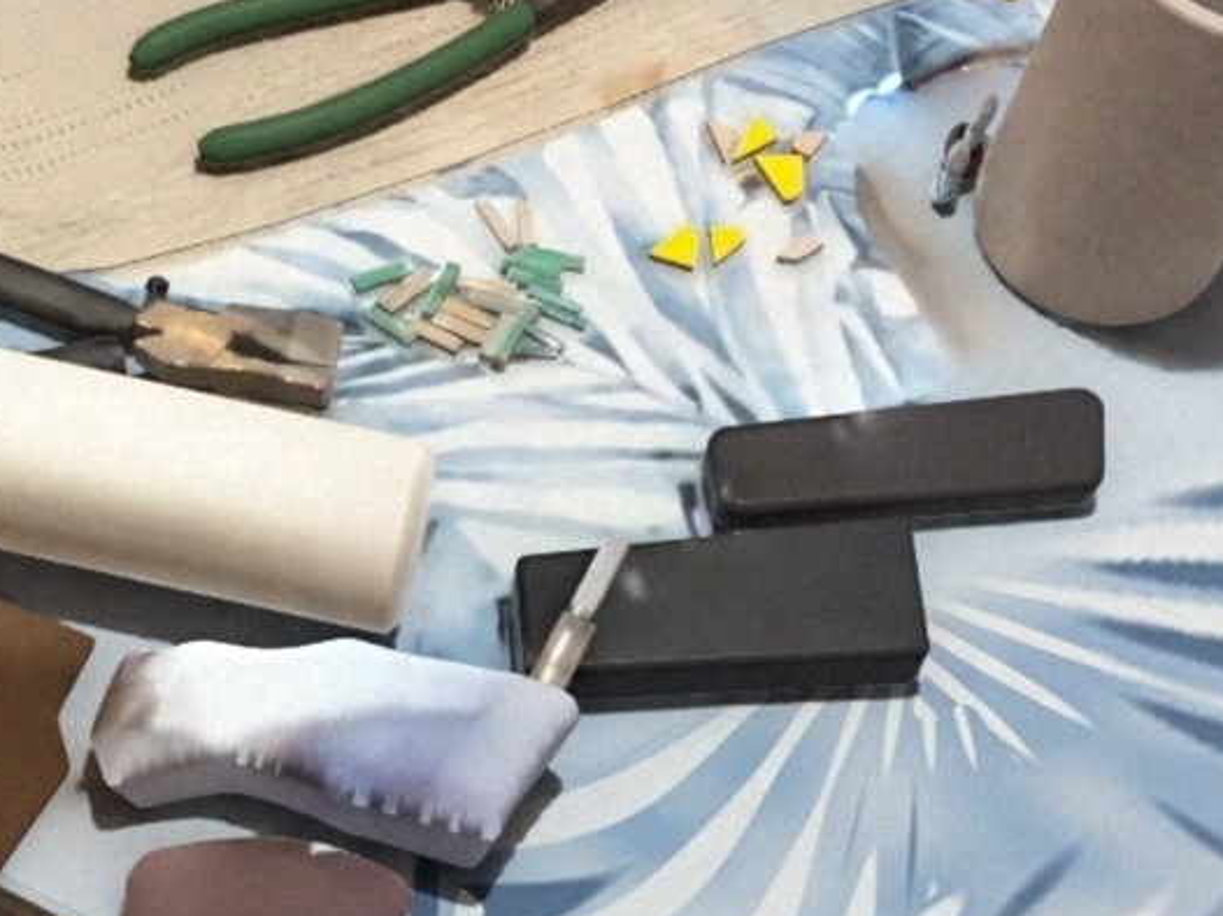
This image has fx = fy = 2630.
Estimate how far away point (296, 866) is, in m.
0.755
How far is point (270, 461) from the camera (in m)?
0.775
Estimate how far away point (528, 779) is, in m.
0.763
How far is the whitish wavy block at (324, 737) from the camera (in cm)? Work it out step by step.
True size: about 13.0 cm
Opposite edges: (105, 696), (536, 777)
Size in pixels = sqrt((536 - 105)^2 + (777 - 696)^2) = 439 px
Distance = focal length * true size / size in pixels = 2630 * 13.0 / 439 = 77.9 cm
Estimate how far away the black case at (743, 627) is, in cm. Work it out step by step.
True size: about 5.0 cm
Opposite edges: (734, 532), (750, 692)
Size in pixels = sqrt((750 - 734)^2 + (692 - 532)^2) = 161 px
Distance = focal length * true size / size in pixels = 2630 * 5.0 / 161 = 81.7 cm
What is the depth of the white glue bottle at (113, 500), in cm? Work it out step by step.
True size: about 5.9 cm
Opposite edges: (98, 571), (140, 379)
Size in pixels = sqrt((140 - 98)^2 + (571 - 379)^2) = 197 px
Distance = focal length * true size / size in pixels = 2630 * 5.9 / 197 = 78.8 cm
